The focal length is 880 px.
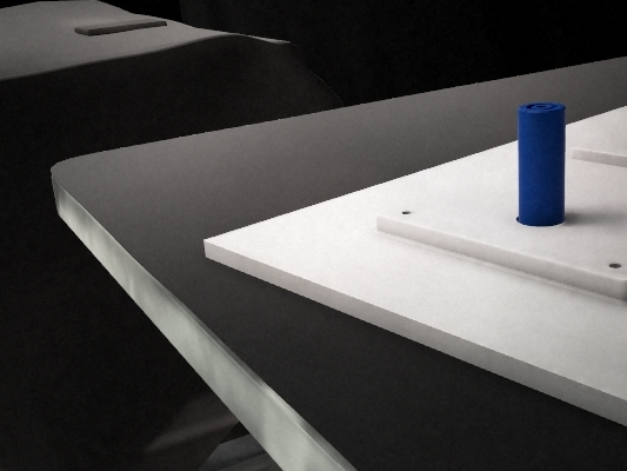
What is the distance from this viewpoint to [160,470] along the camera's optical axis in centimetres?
130.9

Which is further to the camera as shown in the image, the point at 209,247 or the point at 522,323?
the point at 209,247

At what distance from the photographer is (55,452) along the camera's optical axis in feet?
4.045

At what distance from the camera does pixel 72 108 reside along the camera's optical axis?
1156 mm

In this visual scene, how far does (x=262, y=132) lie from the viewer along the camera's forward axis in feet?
1.873

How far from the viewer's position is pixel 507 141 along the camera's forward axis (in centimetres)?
49.4

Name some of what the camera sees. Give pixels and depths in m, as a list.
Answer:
- larger blue peg [535,126]: 0.299 m

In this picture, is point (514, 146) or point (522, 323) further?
point (514, 146)

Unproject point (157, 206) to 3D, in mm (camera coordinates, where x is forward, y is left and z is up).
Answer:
(427, 76, 14)

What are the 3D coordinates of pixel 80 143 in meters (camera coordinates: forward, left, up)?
(1.169, 0.307, 0.122)

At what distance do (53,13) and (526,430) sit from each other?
189.7 cm

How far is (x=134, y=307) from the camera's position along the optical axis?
4.094 feet

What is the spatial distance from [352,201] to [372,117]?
0.713ft

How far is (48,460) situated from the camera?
1.230 m

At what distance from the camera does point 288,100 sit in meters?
1.297

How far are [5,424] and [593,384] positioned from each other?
3.630 feet

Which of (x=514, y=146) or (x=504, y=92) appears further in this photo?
(x=504, y=92)

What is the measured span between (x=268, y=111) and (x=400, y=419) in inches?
42.84
